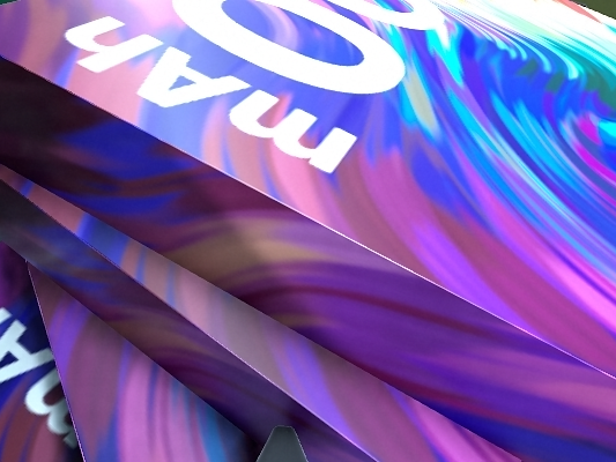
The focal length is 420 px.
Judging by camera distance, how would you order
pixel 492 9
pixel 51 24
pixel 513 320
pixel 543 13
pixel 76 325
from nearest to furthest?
pixel 513 320 < pixel 51 24 < pixel 76 325 < pixel 492 9 < pixel 543 13

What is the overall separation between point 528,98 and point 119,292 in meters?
0.14

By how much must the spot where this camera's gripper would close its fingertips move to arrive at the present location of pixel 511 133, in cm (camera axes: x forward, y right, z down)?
(2.1, 6.4, -8.0)

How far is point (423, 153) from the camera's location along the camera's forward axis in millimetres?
103

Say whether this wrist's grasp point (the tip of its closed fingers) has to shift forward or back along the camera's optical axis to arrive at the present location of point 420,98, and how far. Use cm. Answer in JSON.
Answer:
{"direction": "forward", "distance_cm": 2.1}

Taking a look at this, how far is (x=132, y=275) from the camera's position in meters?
0.10

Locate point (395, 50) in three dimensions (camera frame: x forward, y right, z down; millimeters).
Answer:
(143, 29, -61)

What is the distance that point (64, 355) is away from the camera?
119 mm

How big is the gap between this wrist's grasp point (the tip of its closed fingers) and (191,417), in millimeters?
30

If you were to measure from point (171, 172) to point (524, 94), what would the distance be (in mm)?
122

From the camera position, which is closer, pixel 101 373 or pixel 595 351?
pixel 595 351

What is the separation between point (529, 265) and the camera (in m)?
0.09

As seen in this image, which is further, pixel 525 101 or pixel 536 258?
pixel 525 101

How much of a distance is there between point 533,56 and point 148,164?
0.16 m

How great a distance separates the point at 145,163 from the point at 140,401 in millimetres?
69

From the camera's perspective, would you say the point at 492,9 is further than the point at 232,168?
Yes

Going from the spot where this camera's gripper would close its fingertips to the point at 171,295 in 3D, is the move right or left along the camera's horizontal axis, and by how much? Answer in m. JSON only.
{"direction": "left", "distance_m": 0.026}

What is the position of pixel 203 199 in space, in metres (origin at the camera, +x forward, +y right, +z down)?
(0.087, -0.021, -0.007)

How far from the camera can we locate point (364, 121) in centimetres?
10.6

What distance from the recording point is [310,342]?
0.10 meters

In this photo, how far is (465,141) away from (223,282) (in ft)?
0.24

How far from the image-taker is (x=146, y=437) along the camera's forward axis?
111mm

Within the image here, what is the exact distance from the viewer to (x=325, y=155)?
92 mm

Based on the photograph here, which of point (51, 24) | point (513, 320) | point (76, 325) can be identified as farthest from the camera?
point (76, 325)

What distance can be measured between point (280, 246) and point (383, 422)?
4.5 centimetres

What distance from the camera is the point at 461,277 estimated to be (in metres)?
0.08

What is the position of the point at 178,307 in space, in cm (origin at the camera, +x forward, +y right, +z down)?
(9.8, -3.0, 1.8)
